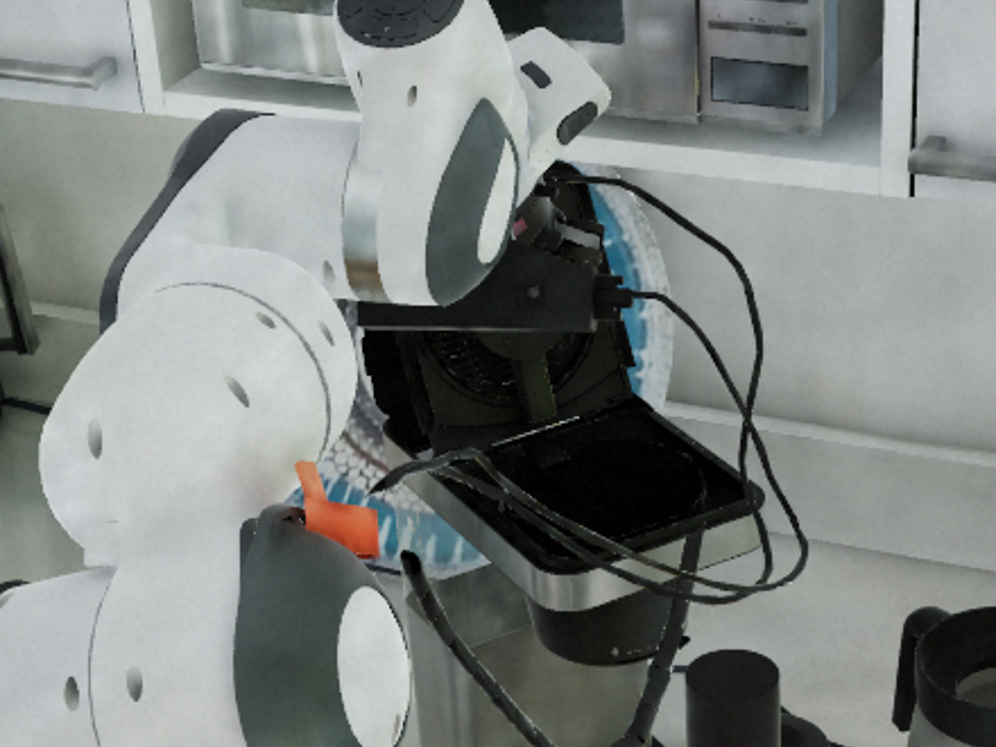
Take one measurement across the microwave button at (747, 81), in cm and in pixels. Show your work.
Physical span ≈ 6.4 cm
Edges: (713, 78), (808, 87)
Apparent span = √((808 - 713)² + (87 - 78)²) = 95 px
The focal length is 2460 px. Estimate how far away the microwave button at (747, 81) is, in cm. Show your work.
Distance from the camera = focal length · physical span / apparent span = 2460 · 6.4 / 95 = 165.7 cm
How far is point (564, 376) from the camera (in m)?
1.691
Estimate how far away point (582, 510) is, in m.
1.710
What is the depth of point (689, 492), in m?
1.665
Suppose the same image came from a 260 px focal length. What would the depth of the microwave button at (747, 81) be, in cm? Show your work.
Distance from the camera = focal length · physical span / apparent span = 260 · 6.4 / 95 = 17.5 cm
